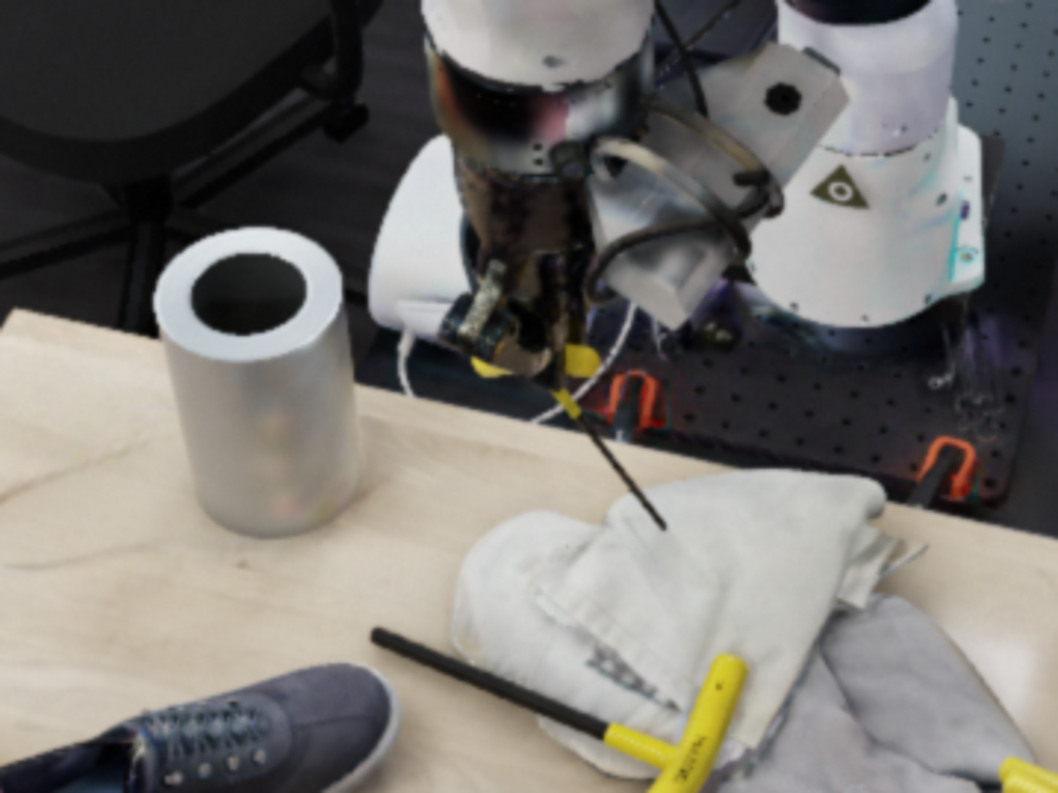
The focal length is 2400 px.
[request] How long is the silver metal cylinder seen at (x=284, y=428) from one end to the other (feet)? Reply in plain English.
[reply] It's about 0.6 feet long.
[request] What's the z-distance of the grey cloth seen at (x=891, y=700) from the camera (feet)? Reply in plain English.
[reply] Its depth is about 4.2 feet.
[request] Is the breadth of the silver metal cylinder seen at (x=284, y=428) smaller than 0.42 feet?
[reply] yep
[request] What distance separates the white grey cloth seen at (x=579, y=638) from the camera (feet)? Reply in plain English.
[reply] About 4.3 feet from the camera.
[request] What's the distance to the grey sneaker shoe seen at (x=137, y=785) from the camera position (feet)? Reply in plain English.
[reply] It's 3.9 feet away.
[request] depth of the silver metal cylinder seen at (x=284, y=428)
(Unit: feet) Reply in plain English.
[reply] I'd estimate 4.3 feet.
